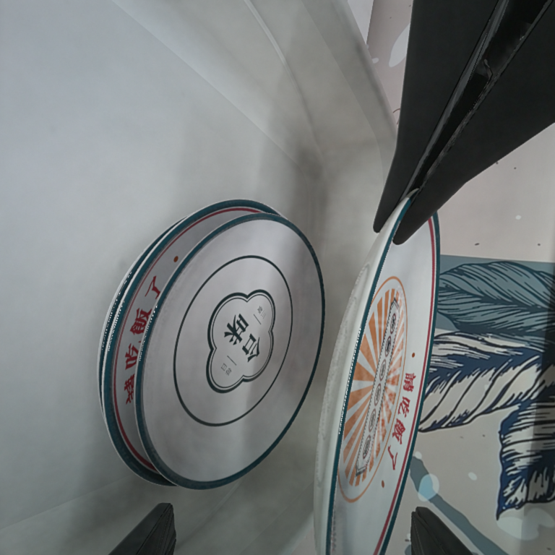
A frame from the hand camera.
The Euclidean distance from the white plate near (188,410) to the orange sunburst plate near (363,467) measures 100 mm.
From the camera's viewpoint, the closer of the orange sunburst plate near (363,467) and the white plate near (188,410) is the orange sunburst plate.
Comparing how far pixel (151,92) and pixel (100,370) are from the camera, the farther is pixel (151,92).
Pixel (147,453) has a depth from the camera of 147 mm.
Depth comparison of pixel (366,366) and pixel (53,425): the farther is pixel (53,425).
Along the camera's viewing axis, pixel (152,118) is 179 mm out.
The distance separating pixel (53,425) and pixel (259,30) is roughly 244 mm.
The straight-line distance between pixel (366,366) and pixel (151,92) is 188 mm.
